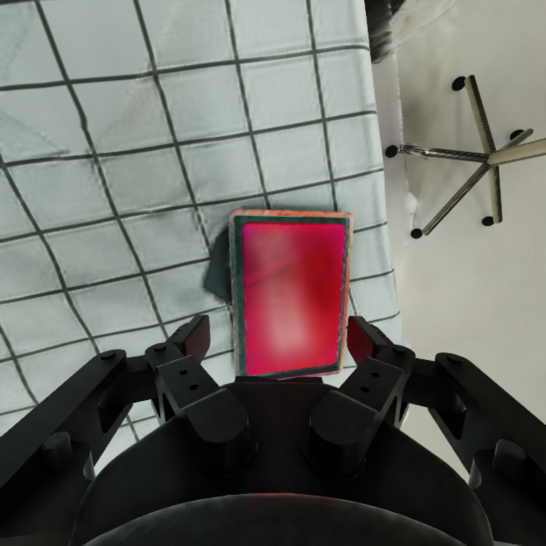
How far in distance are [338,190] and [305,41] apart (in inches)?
3.50

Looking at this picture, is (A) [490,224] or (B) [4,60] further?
(A) [490,224]

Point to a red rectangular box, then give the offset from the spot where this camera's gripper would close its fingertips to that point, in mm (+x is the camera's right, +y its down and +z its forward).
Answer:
(289, 279), offset (8, -29, 11)

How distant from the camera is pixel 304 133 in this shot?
0.499ft

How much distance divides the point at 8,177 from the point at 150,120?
0.281ft

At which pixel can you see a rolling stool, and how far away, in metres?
[491,156], 0.776 metres

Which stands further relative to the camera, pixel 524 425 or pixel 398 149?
pixel 398 149

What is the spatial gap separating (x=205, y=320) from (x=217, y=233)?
0.194 ft

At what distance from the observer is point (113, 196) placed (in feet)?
0.464

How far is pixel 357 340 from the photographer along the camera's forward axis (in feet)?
0.410

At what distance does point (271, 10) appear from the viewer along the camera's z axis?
135mm

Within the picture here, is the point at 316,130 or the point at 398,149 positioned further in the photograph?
the point at 398,149

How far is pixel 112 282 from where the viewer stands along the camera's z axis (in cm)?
15.6

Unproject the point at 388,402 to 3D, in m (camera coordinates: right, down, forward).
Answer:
(0.033, 0.036, 0.066)

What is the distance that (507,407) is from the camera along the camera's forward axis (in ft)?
0.222

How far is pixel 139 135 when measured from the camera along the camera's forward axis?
140mm

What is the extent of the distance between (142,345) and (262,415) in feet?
0.450

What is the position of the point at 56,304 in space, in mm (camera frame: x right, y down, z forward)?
(-139, 20, 150)

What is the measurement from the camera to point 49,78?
0.419 ft
